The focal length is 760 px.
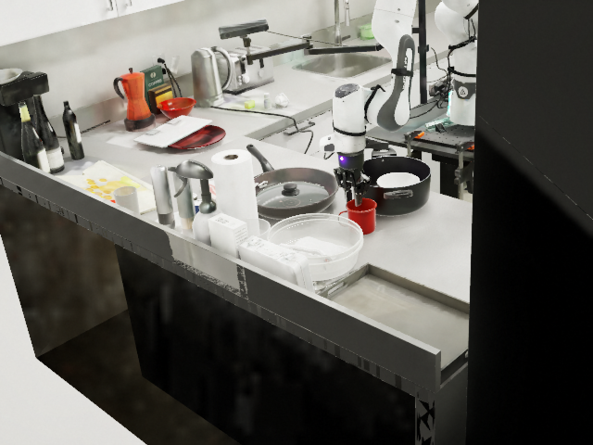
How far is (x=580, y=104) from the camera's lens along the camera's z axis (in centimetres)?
110.2

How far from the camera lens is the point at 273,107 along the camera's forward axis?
3302 mm

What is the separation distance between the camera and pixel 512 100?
1179 mm

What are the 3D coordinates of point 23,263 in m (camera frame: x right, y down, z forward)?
(-1.142, 0.173, 3.166)

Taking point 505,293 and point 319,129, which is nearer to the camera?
point 505,293

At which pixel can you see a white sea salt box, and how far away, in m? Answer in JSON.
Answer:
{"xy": [222, 227], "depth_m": 1.947}

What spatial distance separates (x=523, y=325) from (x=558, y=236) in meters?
0.203

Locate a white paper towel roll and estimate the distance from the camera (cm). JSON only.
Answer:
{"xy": [229, 185], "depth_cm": 204.9}

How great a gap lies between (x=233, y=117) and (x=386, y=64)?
3.141 ft

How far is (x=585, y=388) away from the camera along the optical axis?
4.254ft

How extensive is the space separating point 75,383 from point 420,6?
203.8 cm

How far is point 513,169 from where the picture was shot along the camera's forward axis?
4.024 ft

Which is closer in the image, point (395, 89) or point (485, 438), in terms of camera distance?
point (485, 438)

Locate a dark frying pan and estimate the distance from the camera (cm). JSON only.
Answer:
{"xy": [292, 172], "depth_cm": 253.9}

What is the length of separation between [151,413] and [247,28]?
4.956 feet

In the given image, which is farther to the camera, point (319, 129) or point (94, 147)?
point (319, 129)

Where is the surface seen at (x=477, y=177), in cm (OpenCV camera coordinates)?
(30.8, -7.6, 128.4)

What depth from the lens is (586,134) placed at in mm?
1113

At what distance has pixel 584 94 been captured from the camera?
1.092 m

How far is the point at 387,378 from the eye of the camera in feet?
5.439
